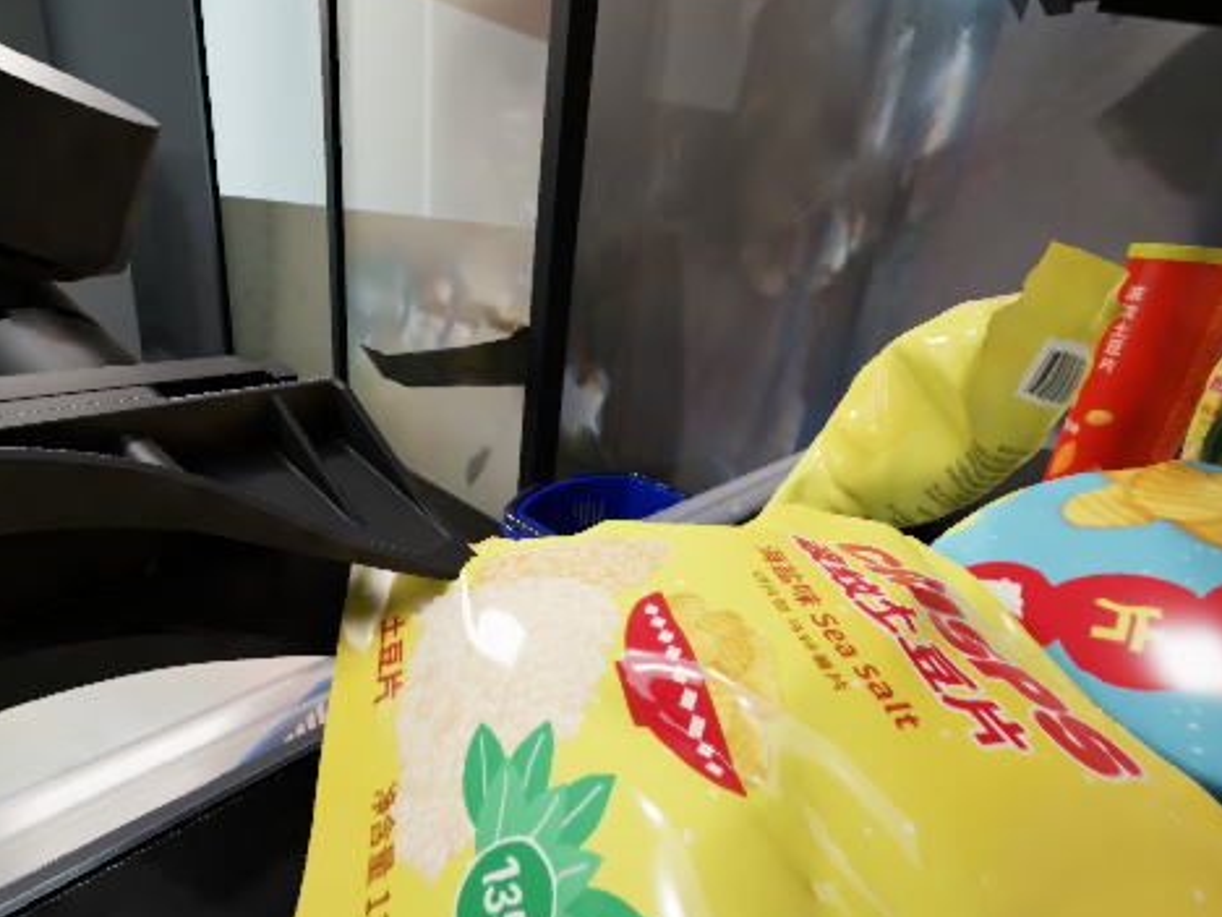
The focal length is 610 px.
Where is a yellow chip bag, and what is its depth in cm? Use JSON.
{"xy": [936, 442], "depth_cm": 30.5}
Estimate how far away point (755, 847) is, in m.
0.10
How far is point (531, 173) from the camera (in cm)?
102.6
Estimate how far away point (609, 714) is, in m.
0.13
